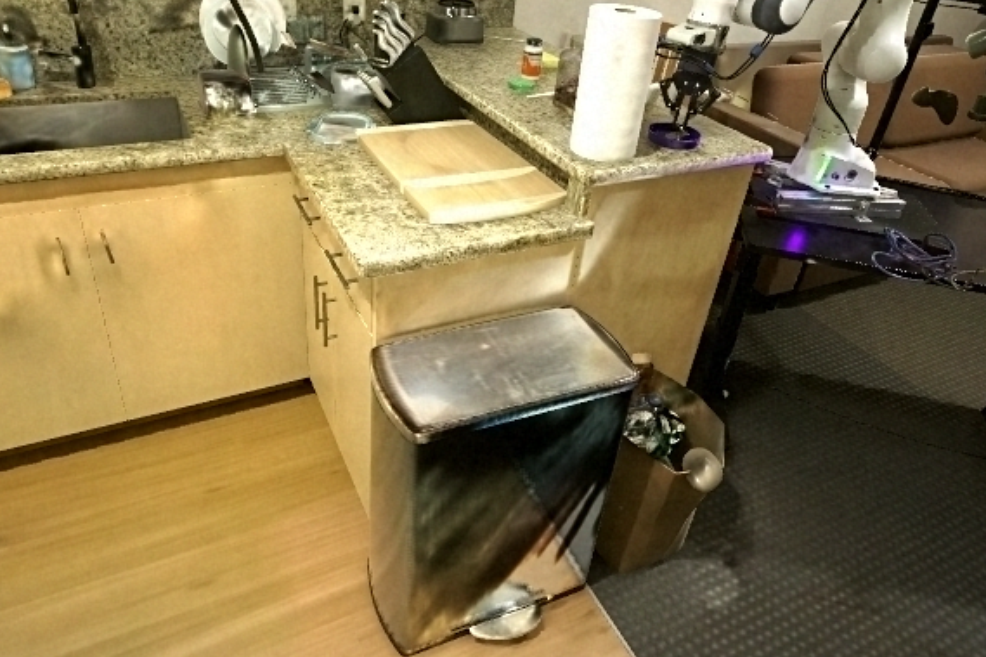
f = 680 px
The span of the pedal bin from edge to edge is 50 centimeters.
Measured end to end, the white paper towel roll is approximately 30 centimeters.
Relative to the camera, the white paper towel roll sits at a depth of 128 centimeters.
Looking at the knife block and the dark grey appliance, what sits nearer the lens is the knife block.
The estimated width of the white paper towel roll is 13 centimeters.
The maximum extent of the pedal bin is roughly 71 centimeters.
